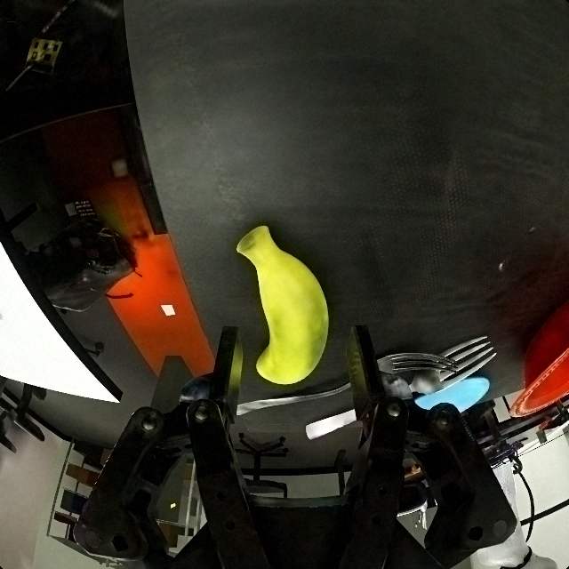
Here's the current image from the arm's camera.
Depth to the yellow banana located at (294,302), please.
Approx. 0.107 m
Report the depth value at the surface at (378,19).
Approx. 0.061 m
In this picture, how far from the camera is the silver fork located at (388,364)?
Approx. 0.180 m
the silver utensil located at (432,382) further from lens than the surface at (43,140)
Answer yes or no.
No
Find the depth of the surface at (295,18).
Approx. 0.063 m
What depth would a depth sensor at the camera report for the surface at (268,152)?
Approx. 0.096 m
Please determine how far apart the silver fork located at (388,364) and the silver utensil located at (432,382) are.
Approx. 0.038 m
In this picture, how far from the camera is the surface at (527,103)?
Approx. 0.070 m
